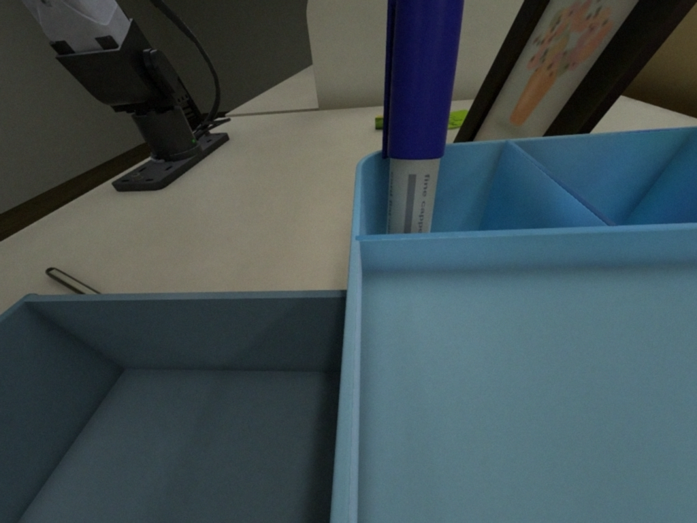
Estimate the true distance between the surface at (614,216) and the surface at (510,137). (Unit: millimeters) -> approximately 158 millimetres
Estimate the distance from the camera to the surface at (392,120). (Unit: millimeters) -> approximately 67 millimetres
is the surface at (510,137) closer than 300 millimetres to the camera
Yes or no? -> yes
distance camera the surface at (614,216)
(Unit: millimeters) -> approximately 92 millimetres
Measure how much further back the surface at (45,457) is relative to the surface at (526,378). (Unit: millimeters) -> approximately 28 millimetres
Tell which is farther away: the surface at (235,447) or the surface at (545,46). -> the surface at (545,46)
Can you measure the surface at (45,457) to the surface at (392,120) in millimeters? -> approximately 121 millimetres
